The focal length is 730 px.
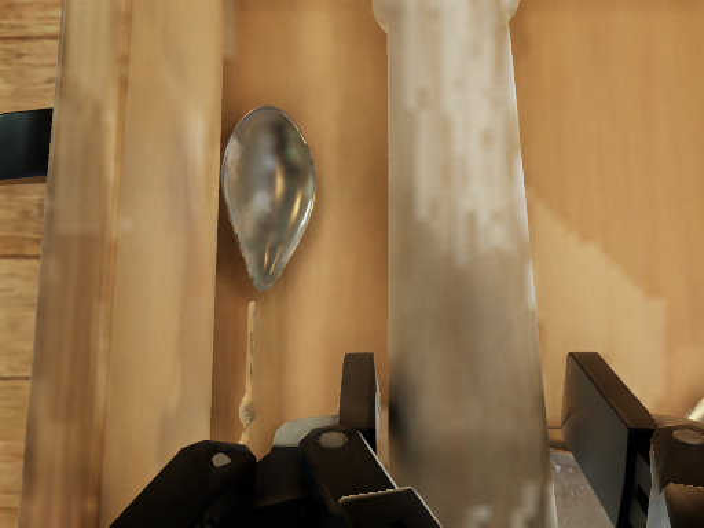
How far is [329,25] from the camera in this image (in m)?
0.23

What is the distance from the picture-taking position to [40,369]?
116mm

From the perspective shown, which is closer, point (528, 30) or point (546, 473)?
point (546, 473)

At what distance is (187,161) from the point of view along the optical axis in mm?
175

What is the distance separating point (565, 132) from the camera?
8.62 inches

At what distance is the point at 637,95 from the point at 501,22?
0.197ft

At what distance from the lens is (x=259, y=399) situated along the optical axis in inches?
8.02

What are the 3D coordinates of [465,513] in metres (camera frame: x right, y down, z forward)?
(0.023, 0.050, 0.146)

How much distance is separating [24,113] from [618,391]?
68.4cm

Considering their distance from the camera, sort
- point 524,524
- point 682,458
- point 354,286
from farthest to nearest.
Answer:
point 354,286 → point 524,524 → point 682,458

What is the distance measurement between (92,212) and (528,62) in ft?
0.50

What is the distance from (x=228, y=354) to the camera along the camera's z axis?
0.21 m

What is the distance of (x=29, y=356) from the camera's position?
806 mm

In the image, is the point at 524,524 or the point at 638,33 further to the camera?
the point at 638,33

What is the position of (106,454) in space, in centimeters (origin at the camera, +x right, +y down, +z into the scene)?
(-3.9, 3.0, 11.6)

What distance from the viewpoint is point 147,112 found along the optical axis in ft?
0.46

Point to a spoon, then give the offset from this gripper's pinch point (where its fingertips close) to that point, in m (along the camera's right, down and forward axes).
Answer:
(279, 164), offset (-0.048, -0.058, 0.035)

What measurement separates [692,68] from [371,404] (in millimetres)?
156
